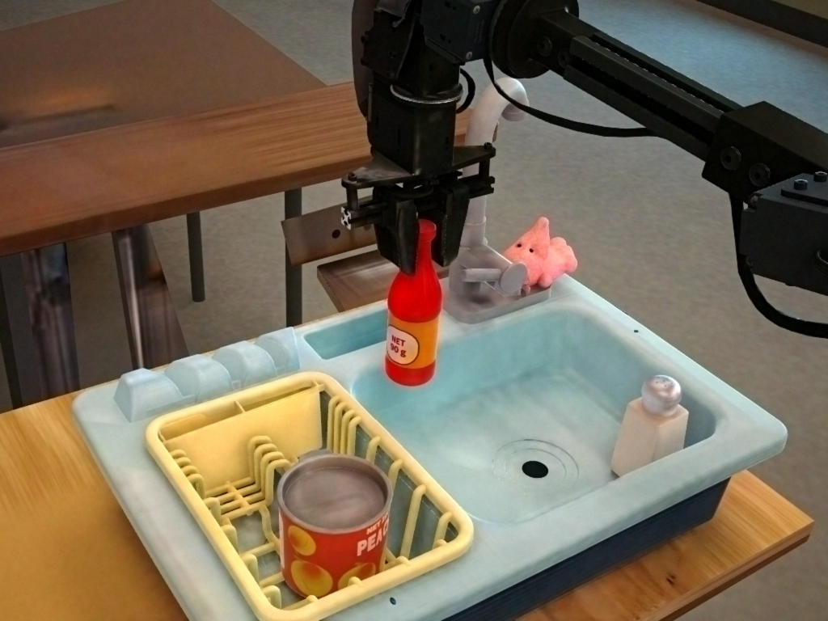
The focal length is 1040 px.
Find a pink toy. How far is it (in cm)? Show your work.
Pixel: (536, 254)
Edge pixels: (520, 237), (555, 279)
Span in the image = sqrt((555 - 520)^2 + (279 - 237)^2) = 55 px
Physical span ≈ 4.2 cm
Distance from the camera = focal length * physical span / span in the image = 1040 * 4.2 / 55 = 79.4 cm
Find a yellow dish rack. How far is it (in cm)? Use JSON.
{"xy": [239, 420], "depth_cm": 65.2}
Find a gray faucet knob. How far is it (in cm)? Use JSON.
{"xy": [513, 271], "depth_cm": 73.4}
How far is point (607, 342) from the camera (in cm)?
77.4
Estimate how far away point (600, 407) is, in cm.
78.0
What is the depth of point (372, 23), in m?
0.593
